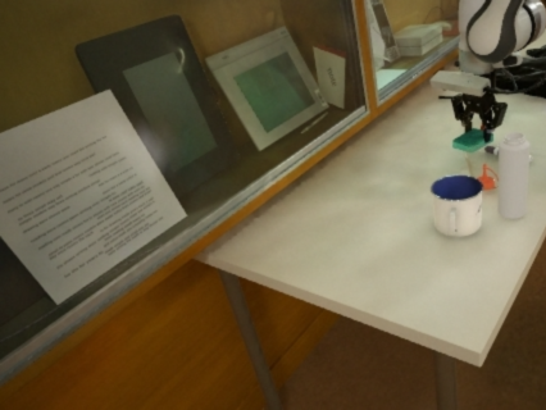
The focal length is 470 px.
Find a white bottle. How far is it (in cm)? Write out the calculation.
Location: (509, 206)
Edge pixels: (514, 132), (514, 219)
Span in pixels = 219 - 132 = 87 px
True span ≈ 16.9 cm
Depth = focal length * true span / span in pixels = 470 * 16.9 / 87 = 91.3 cm
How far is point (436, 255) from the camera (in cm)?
87.0
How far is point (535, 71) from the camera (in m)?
1.50
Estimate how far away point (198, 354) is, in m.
1.25
